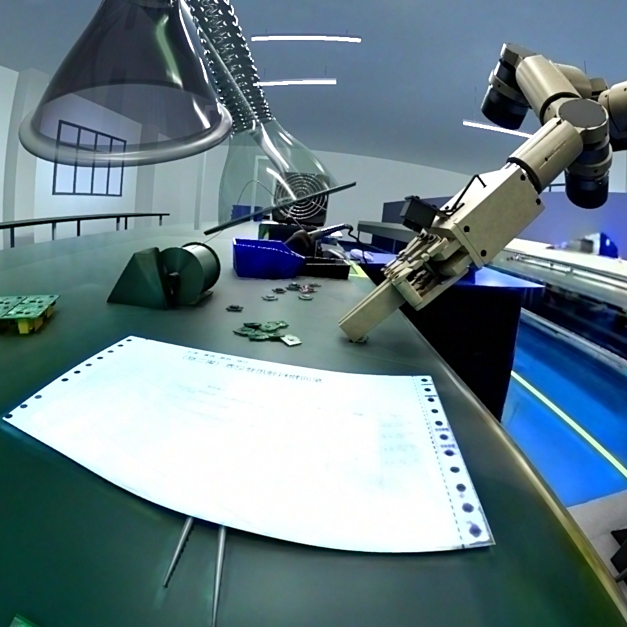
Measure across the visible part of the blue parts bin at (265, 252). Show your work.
Real span ≈ 12.0 cm
Edges: (233, 257), (303, 262)
Span in pixels = √((303 - 233)² + (262 - 257)²) = 70 px
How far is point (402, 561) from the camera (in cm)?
9.3
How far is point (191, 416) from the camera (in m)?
0.163
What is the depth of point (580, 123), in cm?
21.6
